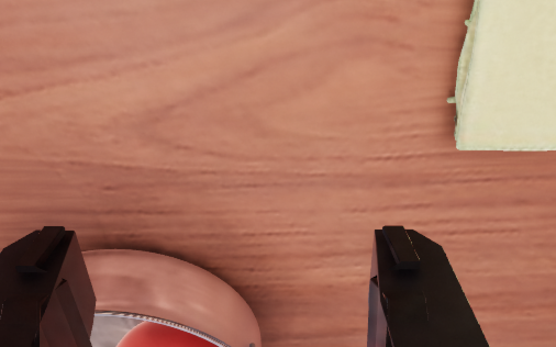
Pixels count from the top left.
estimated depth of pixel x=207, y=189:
0.222 m
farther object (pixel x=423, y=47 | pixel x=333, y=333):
pixel x=333, y=333
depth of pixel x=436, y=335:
0.112 m
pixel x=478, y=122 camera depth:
0.189 m
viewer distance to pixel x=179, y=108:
0.201 m
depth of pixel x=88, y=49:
0.190 m
